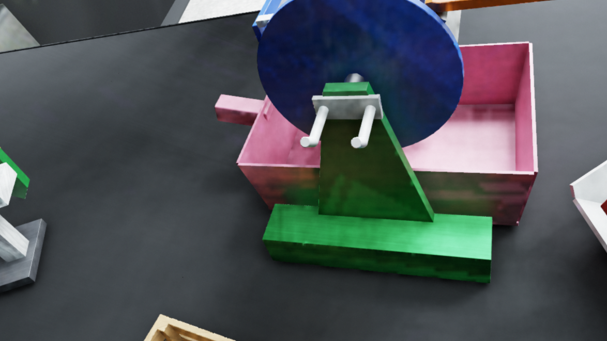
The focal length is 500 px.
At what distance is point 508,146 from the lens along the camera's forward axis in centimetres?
35.9

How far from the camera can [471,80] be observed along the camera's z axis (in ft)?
1.250

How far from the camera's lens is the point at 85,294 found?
369 millimetres

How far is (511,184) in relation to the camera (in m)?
0.287

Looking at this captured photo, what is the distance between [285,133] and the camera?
404 millimetres

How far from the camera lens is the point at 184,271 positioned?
1.186 ft

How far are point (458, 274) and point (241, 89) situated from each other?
28.6 centimetres

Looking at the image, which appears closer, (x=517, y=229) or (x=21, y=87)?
(x=517, y=229)

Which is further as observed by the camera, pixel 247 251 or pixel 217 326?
pixel 247 251

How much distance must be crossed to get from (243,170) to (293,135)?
0.290 feet

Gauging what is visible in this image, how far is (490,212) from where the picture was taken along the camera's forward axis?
313mm

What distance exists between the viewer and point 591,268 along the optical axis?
293 mm

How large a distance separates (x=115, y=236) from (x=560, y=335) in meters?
0.319

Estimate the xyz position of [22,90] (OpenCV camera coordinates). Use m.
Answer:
(-0.341, -0.098, 0.605)

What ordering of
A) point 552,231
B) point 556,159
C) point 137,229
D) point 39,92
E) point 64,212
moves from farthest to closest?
point 39,92, point 64,212, point 137,229, point 556,159, point 552,231

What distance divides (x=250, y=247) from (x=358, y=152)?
127 millimetres

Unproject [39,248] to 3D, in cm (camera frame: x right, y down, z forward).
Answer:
(-21.5, 6.4, 40.7)

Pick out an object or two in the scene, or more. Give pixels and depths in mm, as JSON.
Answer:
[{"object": "rotating drum", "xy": [401, 90], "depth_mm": 262}, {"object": "numbered rack", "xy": [7, 263], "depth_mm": 397}]
